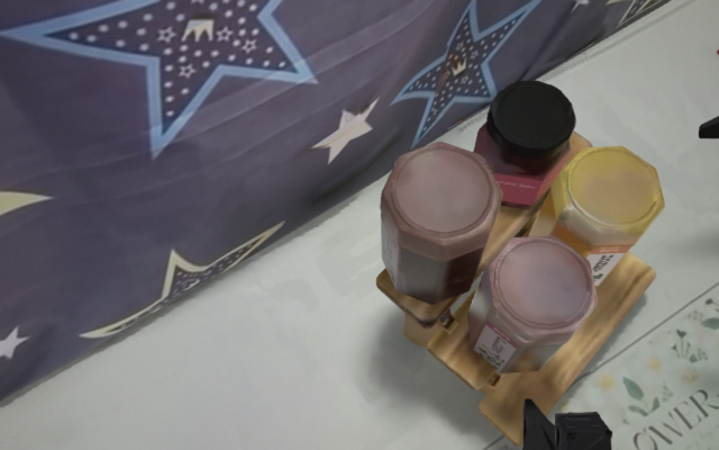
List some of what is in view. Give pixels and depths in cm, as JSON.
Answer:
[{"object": "tall dark brown jar", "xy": [420, 276], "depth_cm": 42.9}]

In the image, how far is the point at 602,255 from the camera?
1.520ft

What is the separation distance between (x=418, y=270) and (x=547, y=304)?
82 mm

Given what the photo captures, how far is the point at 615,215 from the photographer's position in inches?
17.08

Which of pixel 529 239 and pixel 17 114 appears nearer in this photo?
pixel 17 114

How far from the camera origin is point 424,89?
630 millimetres

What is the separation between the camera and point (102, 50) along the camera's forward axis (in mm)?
350

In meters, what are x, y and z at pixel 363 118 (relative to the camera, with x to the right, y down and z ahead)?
(0.003, -0.086, 0.542)

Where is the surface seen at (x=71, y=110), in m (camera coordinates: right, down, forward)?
(-0.162, -0.064, 0.374)

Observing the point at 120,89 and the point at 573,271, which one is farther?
the point at 573,271

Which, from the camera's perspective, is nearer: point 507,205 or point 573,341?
point 507,205

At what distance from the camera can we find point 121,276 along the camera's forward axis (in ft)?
1.734

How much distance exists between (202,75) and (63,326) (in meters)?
0.279

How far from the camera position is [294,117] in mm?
479

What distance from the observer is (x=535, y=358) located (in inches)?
18.02

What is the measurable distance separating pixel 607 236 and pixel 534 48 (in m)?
0.325

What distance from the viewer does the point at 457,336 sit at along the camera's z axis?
1.692ft

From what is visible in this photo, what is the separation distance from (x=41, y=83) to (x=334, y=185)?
0.296 meters
